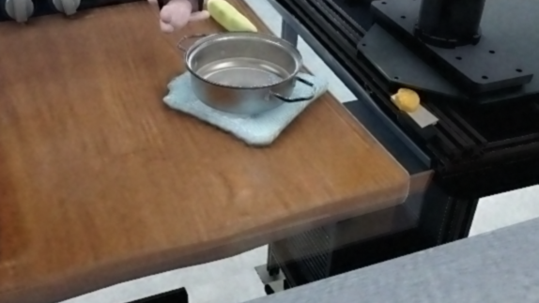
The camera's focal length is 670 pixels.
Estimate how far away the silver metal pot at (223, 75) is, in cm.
55.5
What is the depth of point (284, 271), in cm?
120.4
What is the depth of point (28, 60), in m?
0.64
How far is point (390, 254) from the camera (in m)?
1.09
